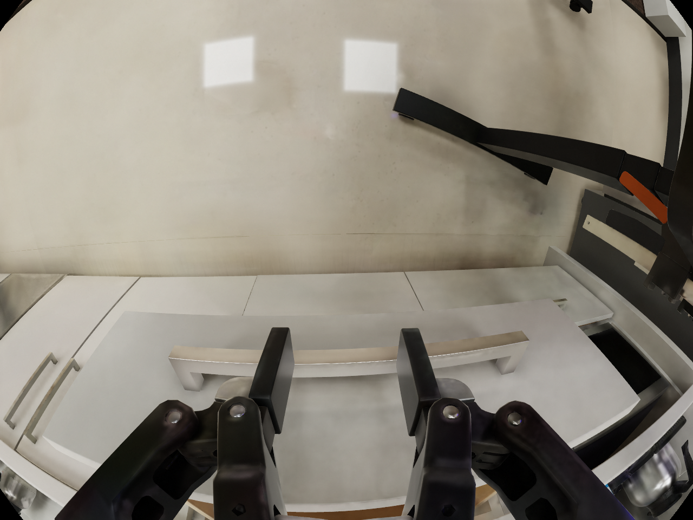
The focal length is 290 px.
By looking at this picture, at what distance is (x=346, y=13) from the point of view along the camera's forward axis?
61.2cm

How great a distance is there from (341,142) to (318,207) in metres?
0.21

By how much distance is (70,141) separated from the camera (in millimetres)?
653

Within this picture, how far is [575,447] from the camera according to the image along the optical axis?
31.4cm

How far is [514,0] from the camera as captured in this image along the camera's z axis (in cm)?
57.0

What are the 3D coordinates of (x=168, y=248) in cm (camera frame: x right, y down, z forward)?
(-63.9, -4.0, 89.1)

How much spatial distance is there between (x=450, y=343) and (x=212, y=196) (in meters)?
0.86

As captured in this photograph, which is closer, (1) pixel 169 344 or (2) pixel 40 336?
(1) pixel 169 344

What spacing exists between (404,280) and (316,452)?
746 mm

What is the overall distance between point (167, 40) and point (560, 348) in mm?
1133

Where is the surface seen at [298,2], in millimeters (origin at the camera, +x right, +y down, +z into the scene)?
(-140, -746, 583)

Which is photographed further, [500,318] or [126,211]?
[126,211]

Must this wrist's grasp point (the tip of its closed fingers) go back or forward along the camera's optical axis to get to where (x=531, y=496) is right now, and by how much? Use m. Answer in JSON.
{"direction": "back", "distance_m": 0.068}

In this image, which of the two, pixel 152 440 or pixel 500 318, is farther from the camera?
pixel 500 318

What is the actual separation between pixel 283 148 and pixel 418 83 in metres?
0.45

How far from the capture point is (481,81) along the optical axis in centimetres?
71.9

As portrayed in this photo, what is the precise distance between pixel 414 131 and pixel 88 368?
898 millimetres

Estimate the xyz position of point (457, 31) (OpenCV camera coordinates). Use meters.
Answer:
(0.344, -0.709, 0.642)

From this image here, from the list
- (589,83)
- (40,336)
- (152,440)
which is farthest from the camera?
(589,83)

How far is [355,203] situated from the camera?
0.88m

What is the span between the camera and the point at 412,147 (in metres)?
0.81

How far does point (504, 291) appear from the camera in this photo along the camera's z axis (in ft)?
2.58

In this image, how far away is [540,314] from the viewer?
0.24 metres

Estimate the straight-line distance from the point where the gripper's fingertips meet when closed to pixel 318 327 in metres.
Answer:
0.12

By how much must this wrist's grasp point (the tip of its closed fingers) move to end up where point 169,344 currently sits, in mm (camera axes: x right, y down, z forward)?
(-144, 34, 82)

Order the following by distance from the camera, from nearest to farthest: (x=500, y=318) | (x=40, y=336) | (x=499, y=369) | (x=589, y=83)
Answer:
(x=499, y=369), (x=500, y=318), (x=40, y=336), (x=589, y=83)

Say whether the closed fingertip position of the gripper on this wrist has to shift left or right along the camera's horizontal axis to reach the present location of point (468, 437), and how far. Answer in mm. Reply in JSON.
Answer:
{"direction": "right", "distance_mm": 31}
